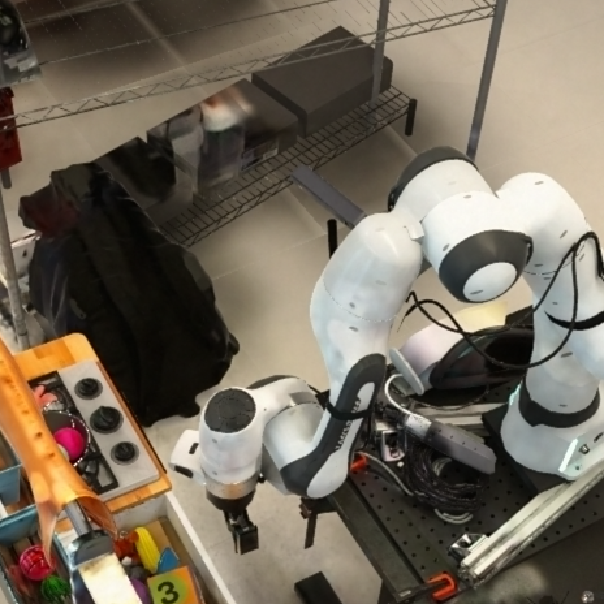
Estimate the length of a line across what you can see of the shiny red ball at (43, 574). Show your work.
Actual size ≈ 9.9 cm
Endpoints: (26, 549), (61, 601)
Size in the image = √((61 - 26)² + (601 - 549)²) = 63 px
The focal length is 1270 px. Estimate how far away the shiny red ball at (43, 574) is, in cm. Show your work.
Depth = focal length · actual size / size in the image = 1270 · 9.9 / 63 = 199.6 cm
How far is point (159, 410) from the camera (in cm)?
293.7
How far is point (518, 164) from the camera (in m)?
3.665
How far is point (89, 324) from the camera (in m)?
2.824
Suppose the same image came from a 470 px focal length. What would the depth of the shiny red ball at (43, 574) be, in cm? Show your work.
Depth = focal length · actual size / size in the image = 470 · 9.9 / 63 = 73.9 cm
